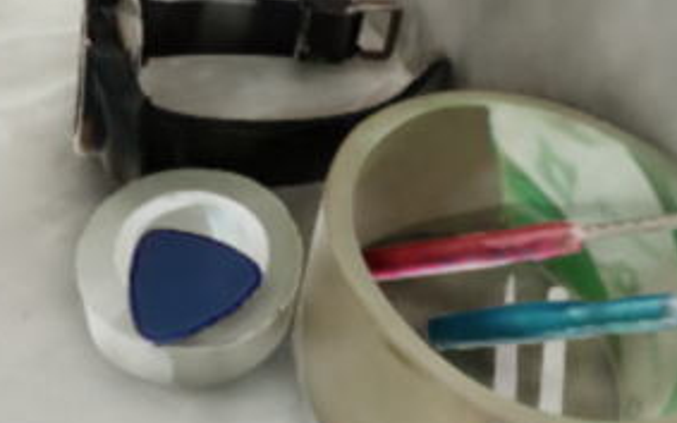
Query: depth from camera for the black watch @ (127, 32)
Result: Roughly 153 mm.
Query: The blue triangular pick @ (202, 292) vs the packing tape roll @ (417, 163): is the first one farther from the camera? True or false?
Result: False.
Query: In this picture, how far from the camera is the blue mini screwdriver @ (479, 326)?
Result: Roughly 149 mm.
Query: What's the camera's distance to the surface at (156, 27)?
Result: Roughly 195 mm.
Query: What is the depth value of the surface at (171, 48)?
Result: Roughly 204 mm.
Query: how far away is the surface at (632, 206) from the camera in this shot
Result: Roughly 154 mm.
